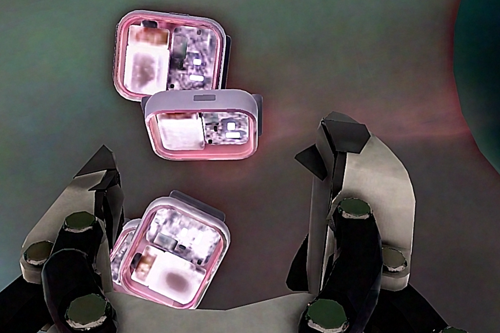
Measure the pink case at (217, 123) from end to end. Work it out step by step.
Real span ≈ 4.9 cm
Edges: (146, 125), (262, 123)
Apparent span = √((262 - 146)² + (125 - 123)²) = 116 px
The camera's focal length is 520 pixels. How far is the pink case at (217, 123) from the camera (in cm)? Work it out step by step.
Distance = focal length × real span / apparent span = 520 × 4.9 / 116 = 22.0 cm
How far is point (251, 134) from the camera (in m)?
0.215
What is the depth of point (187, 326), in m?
0.095
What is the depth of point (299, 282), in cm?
16.7
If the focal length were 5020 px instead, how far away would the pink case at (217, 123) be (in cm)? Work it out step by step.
Distance = focal length × real span / apparent span = 5020 × 4.9 / 116 = 212.1 cm
